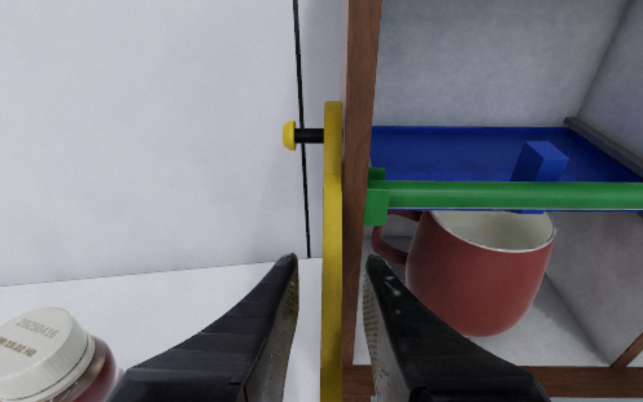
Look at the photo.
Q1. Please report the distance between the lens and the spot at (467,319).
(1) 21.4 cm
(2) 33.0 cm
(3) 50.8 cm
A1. 1

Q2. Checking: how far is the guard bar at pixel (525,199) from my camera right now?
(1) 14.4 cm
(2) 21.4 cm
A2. 1

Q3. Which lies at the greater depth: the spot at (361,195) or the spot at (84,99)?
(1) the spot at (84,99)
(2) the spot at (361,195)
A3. 1

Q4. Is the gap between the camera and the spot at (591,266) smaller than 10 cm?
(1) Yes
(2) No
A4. 2

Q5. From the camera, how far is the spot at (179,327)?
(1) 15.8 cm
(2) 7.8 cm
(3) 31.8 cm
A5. 3

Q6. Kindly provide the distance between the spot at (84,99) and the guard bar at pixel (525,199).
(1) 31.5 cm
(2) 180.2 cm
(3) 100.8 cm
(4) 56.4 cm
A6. 1

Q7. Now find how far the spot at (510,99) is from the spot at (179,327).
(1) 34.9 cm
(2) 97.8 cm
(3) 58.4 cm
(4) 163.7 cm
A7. 1

